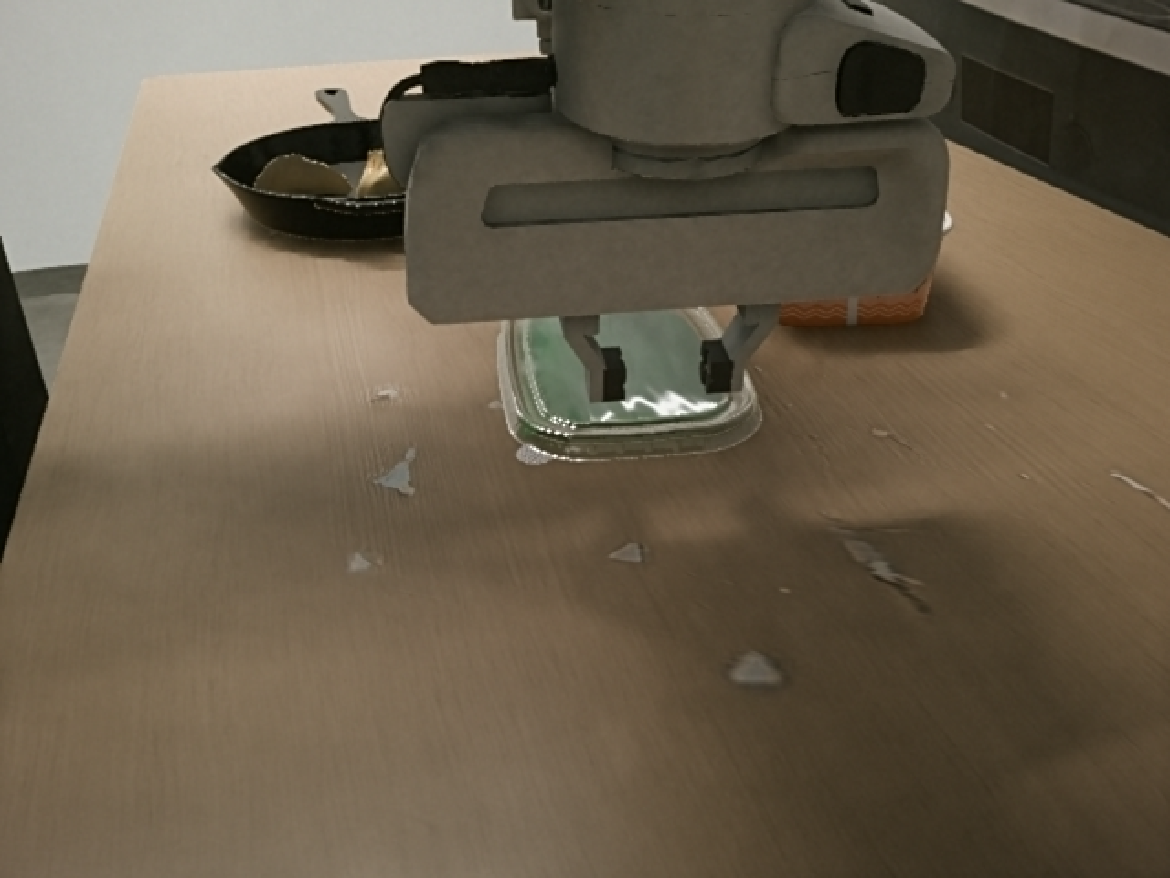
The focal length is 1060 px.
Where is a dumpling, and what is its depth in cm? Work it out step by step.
Location: (329, 182)
Edges: (259, 174), (341, 174)
Span in the image = 341 − 259 = 82 px
Real span ≈ 5.9 cm
Depth = focal length × real span ÷ span in the image = 1060 × 5.9 ÷ 82 = 76.3 cm
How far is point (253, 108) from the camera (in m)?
1.063
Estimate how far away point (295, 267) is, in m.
0.686
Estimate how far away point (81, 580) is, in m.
0.406
